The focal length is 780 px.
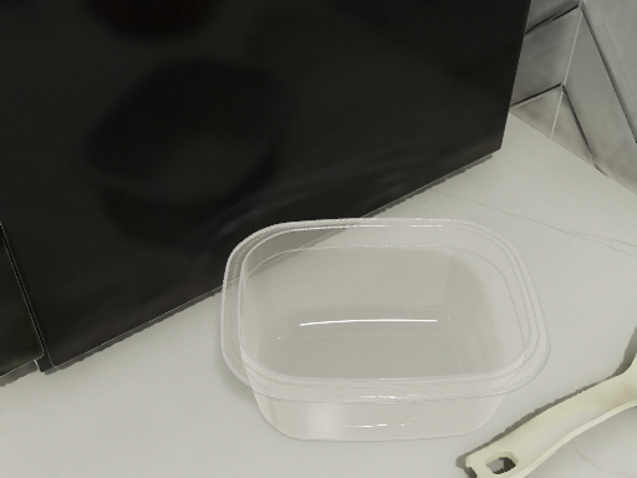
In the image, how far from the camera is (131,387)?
42.1cm

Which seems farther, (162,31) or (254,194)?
(254,194)

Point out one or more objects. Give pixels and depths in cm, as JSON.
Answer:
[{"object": "clear plastic container", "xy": [407, 299], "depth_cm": 44.9}, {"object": "cream plastic ladle", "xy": [551, 426], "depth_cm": 37.6}]

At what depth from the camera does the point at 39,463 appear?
1.271 feet

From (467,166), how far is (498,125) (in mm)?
42

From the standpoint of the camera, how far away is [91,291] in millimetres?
396

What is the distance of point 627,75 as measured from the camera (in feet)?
1.672

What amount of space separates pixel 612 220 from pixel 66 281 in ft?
1.154

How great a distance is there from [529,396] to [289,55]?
0.219 metres

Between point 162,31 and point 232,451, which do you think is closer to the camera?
point 162,31

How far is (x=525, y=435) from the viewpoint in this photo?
37.6 centimetres

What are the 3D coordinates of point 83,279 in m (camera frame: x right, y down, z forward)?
(-0.117, 0.020, 0.388)

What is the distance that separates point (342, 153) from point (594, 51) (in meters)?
0.201

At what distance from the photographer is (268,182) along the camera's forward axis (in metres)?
0.429

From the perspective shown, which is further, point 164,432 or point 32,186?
point 164,432

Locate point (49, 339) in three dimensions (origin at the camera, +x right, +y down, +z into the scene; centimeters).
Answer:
(-13.7, 5.1, 39.7)

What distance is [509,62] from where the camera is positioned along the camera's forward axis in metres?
0.502

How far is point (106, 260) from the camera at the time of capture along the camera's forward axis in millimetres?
390
